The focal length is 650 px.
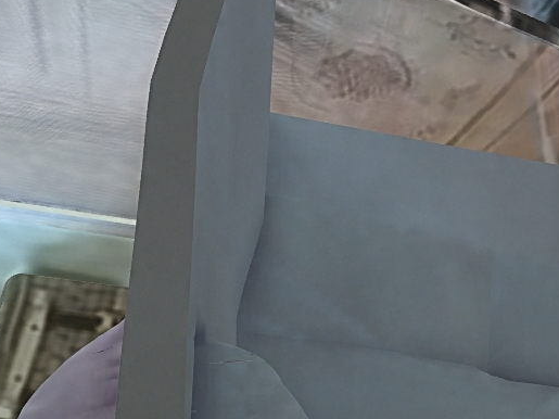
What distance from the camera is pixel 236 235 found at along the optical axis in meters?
0.121

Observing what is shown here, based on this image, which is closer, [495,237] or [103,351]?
[103,351]

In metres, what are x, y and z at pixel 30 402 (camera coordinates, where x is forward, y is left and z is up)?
(0.066, 0.026, -0.020)

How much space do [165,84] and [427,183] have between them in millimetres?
103

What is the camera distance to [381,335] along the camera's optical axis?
143 millimetres

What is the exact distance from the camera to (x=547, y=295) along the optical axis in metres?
0.159

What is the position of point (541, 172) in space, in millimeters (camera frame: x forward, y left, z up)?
(182, -72, 10)

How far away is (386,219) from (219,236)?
0.220ft

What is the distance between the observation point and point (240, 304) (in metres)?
0.139

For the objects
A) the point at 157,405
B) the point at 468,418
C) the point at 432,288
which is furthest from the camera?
the point at 432,288

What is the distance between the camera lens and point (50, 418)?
0.064 m

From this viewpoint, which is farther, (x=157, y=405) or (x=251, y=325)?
(x=251, y=325)

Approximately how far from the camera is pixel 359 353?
0.140m

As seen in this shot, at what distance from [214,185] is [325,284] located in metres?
0.056

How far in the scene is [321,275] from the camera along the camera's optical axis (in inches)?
5.72

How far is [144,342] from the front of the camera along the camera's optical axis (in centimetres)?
6.1

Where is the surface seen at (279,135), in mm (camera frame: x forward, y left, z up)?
(168, 0, 19)

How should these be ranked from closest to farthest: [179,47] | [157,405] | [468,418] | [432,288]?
[157,405], [179,47], [468,418], [432,288]

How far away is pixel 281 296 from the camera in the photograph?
5.56 inches

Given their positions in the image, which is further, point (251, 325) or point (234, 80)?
point (251, 325)

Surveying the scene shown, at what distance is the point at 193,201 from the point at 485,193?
0.119m

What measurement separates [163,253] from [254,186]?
2.53 inches
